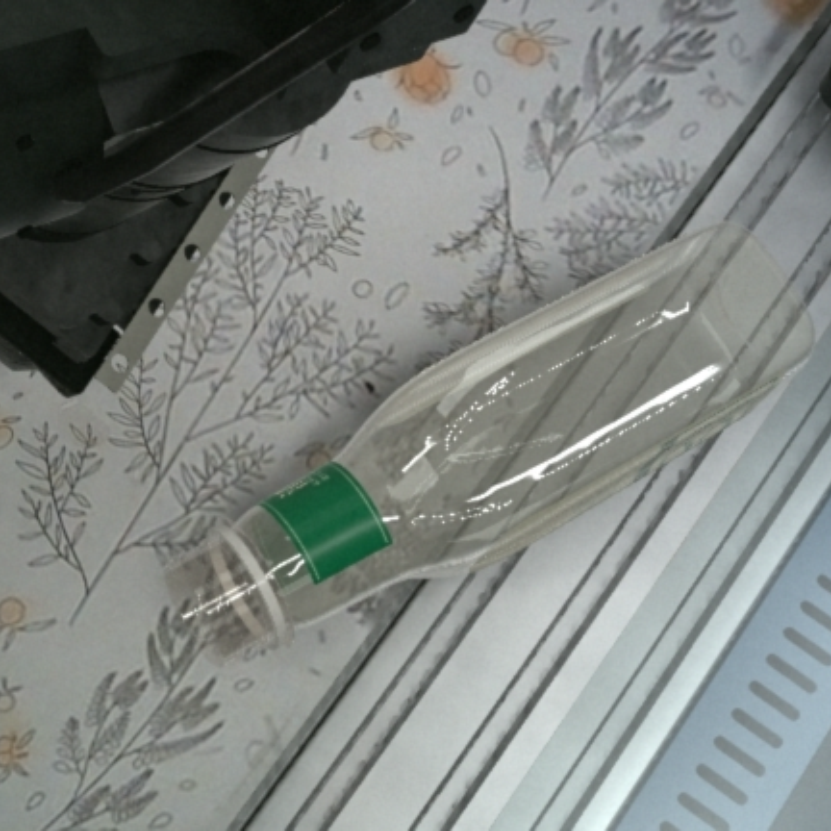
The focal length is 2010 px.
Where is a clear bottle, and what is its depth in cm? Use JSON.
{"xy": [545, 399], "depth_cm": 59.2}
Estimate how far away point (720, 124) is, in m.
0.706
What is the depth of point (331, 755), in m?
0.611
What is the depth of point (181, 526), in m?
0.629
